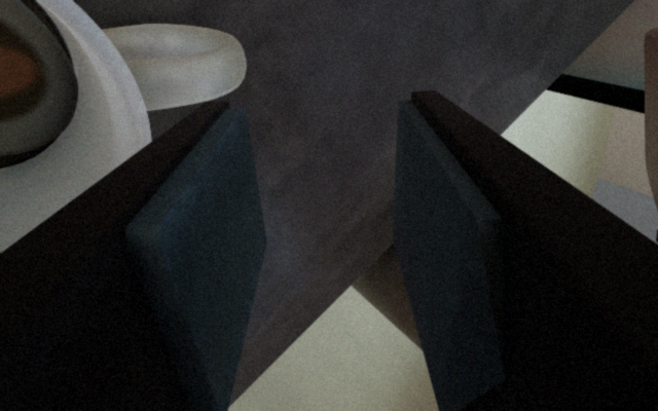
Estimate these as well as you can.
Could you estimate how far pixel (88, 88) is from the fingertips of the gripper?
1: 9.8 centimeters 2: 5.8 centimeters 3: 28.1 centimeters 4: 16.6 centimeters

1

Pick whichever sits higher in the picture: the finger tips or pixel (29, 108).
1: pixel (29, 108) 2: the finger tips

1

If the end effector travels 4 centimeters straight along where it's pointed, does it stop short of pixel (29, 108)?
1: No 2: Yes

2

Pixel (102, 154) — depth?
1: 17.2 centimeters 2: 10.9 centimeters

2

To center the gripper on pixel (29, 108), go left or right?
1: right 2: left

2

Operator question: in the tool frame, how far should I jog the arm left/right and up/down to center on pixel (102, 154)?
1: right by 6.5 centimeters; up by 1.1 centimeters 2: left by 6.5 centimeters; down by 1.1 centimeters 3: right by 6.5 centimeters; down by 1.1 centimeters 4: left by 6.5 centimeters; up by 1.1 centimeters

2

